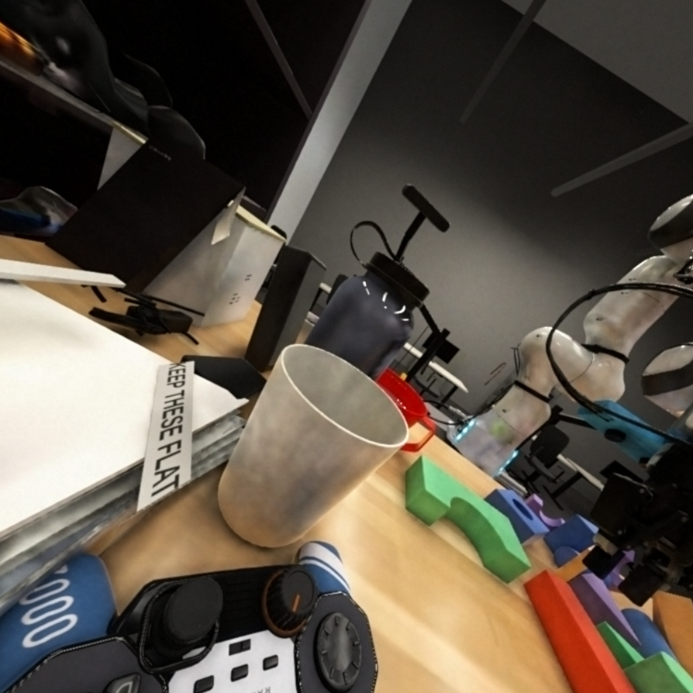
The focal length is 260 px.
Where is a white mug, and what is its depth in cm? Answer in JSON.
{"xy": [307, 449], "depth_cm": 13.5}
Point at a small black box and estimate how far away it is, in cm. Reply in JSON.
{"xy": [277, 319], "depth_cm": 32.2}
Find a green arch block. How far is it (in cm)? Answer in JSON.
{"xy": [494, 548], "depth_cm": 30.9}
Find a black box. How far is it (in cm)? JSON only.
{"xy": [170, 208], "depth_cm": 27.6}
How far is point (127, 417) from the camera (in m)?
0.138
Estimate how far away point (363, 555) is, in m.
0.222
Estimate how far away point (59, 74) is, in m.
0.479
